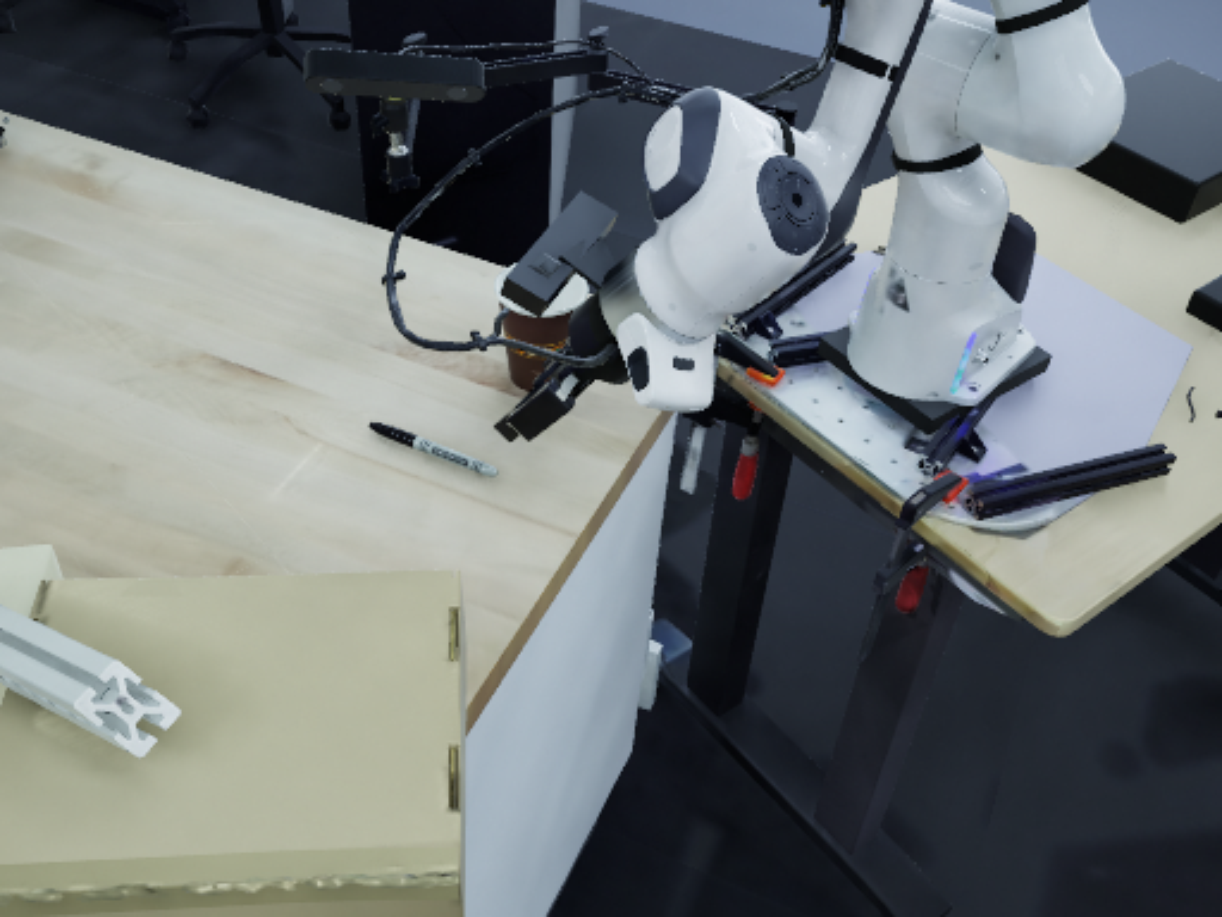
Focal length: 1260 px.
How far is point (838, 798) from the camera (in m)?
1.727
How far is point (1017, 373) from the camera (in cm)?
139.9
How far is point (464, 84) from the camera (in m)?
1.224
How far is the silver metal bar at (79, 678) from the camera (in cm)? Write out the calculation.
True size ≈ 5.0 cm
Endpoints: (60, 716), (95, 650)
Apparent size = √((95 - 60)² + (716 - 650)²) = 75 px
Depth = focal length · true size / apparent size = 1260 · 5.0 / 75 = 84.0 cm
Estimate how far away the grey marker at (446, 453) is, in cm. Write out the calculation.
True size ≈ 8.9 cm
Endpoints: (413, 440), (498, 475)
Apparent size = √((498 - 413)² + (475 - 440)²) = 92 px
Depth = focal length · true size / apparent size = 1260 · 8.9 / 92 = 121.9 cm
